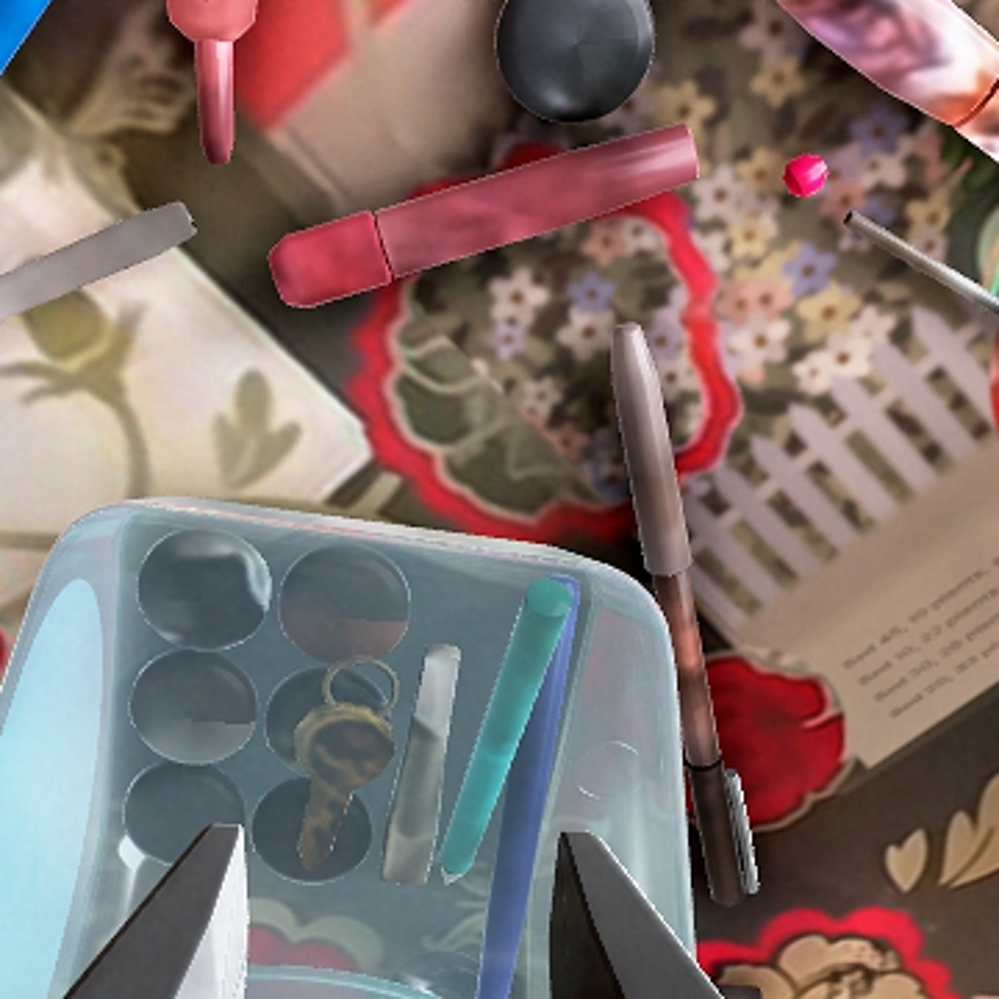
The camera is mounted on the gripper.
From the end effector fingertips to the pink marker @ column 539, row 198 it is 0.139 m.
To line up on point column 564, row 212, the camera view shows the gripper should go up.
In the left-right direction, point column 564, row 212 is displaced from the claw by 0.026 m to the right.
In the gripper's forward direction, the gap from the tips to point column 564, row 212 measures 0.136 m.
